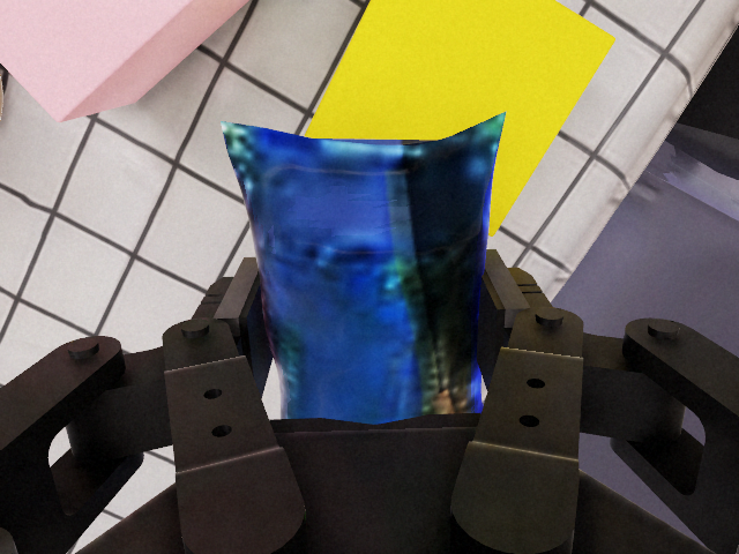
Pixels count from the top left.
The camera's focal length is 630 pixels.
[INFO] pixel <602, 47> camera depth: 18.8 centimeters
[INFO] the blue packet at <341, 336> camera depth: 13.1 centimeters
[INFO] pixel <637, 436> camera depth: 11.1 centimeters
[INFO] pixel <458, 0> camera depth: 18.3 centimeters
